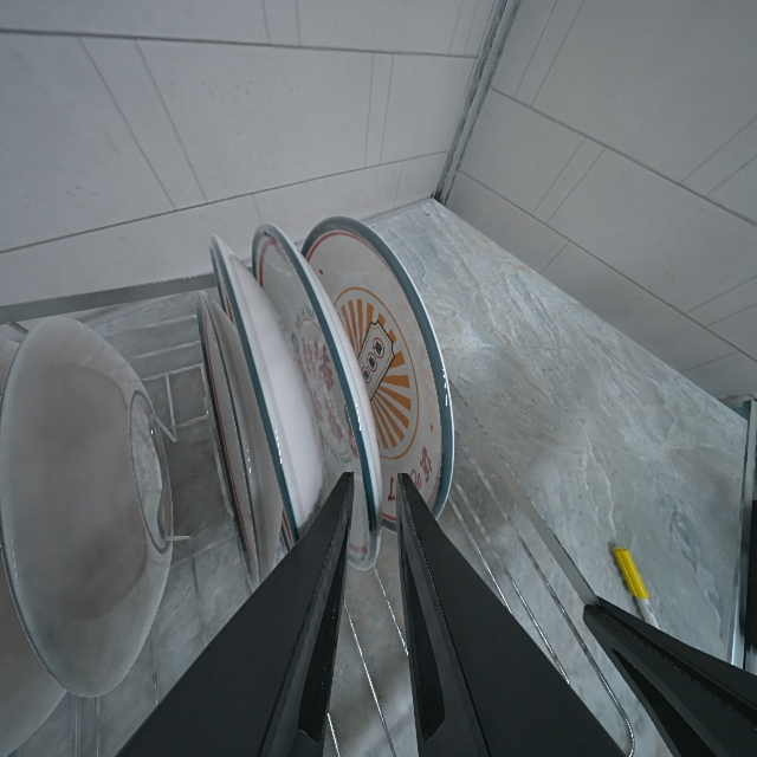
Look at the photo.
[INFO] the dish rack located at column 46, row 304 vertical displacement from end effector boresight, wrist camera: 5.6 centimeters up
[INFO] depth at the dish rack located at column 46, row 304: 15.7 centimeters
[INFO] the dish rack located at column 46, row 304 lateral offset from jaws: 22.8 centimeters left
